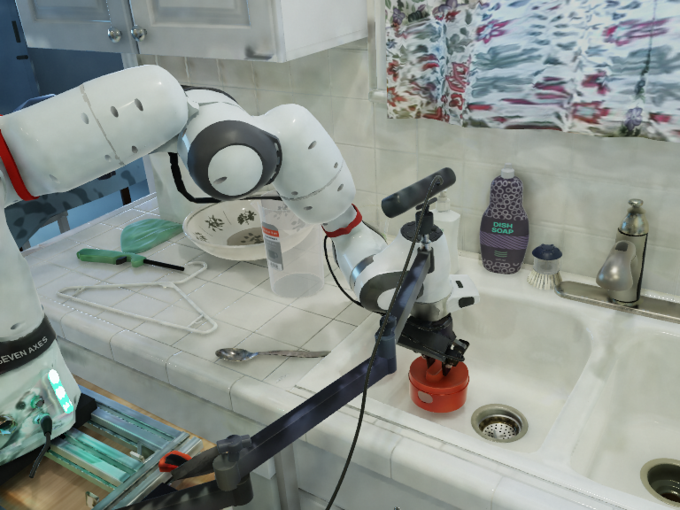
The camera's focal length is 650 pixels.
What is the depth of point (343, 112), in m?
1.52
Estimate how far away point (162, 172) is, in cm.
172.0
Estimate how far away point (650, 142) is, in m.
1.18
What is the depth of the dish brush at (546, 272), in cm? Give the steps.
True span ≈ 5.9 cm
Opposite edges: (530, 272), (560, 273)
Apparent span = √((560 − 530)² + (273 − 272)²) = 30 px
Depth = focal length × true span / apparent span = 650 × 5.9 / 30 = 127.8 cm
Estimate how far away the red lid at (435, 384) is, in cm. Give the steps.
True span ≈ 11.5 cm
Opposite edges: (409, 381), (467, 389)
Apparent span = √((467 − 409)² + (389 − 381)²) = 59 px
Depth = focal length × true span / apparent span = 650 × 11.5 / 59 = 126.7 cm
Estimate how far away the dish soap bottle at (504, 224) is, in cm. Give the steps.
True span ≈ 10.1 cm
Opposite edges: (479, 224), (529, 224)
Apparent span = 529 − 479 = 50 px
Depth = focal length × true span / apparent span = 650 × 10.1 / 50 = 131.3 cm
